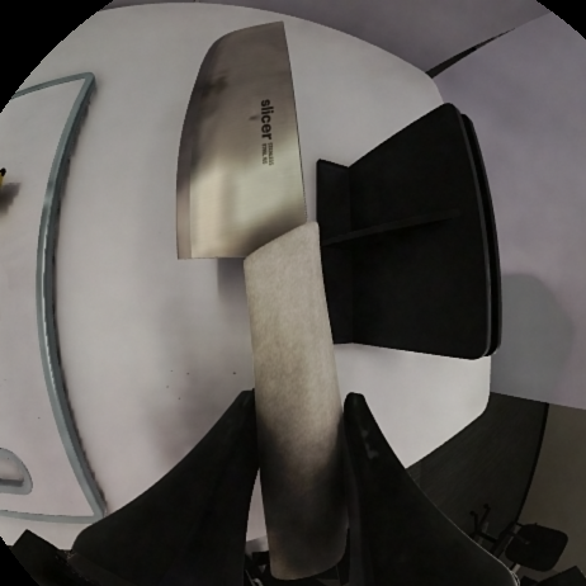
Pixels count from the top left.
**Question:** Tell the distance of the fingers tips to the black knife stand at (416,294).
[a] 7.2 cm
[b] 10.3 cm
**Answer:** b

